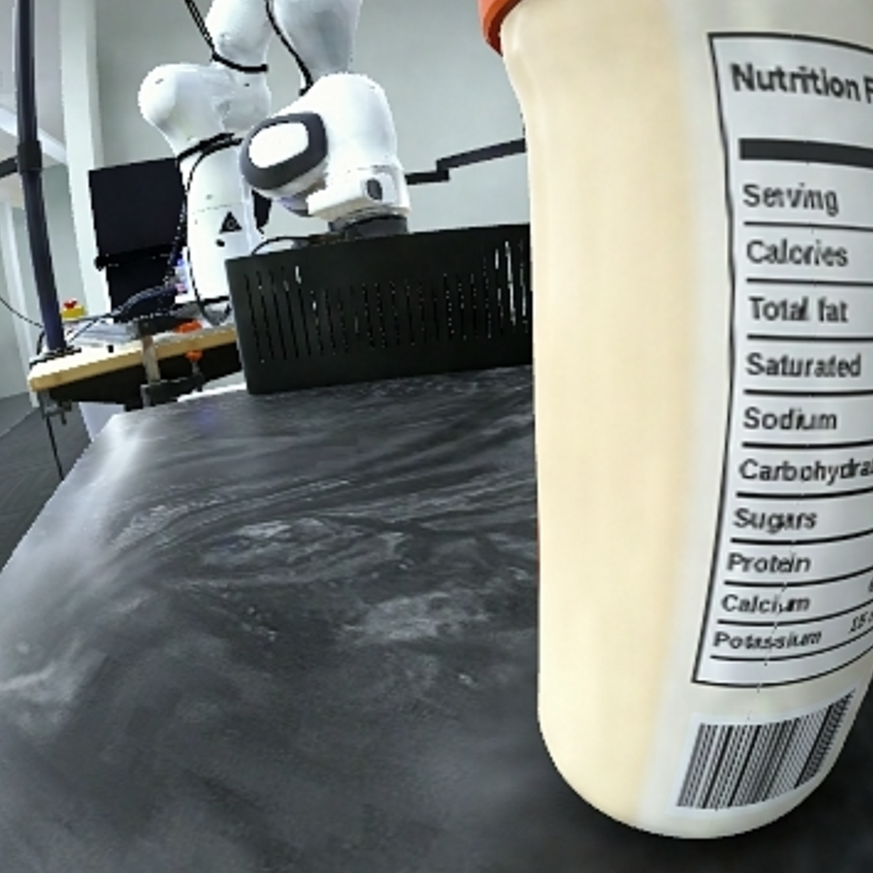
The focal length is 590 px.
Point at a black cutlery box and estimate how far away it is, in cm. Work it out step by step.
Location: (366, 351)
Edges: (376, 237), (392, 379)
Apparent span = √((392 - 376)² + (379 - 237)²) = 143 px
Actual span ≈ 11.0 cm
Depth = focal length · actual span / apparent span = 590 · 11.0 / 143 = 45.4 cm
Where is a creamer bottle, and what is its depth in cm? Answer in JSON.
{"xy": [669, 585], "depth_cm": 6.9}
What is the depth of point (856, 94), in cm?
4.3
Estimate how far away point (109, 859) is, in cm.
9.0
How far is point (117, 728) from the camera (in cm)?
12.8
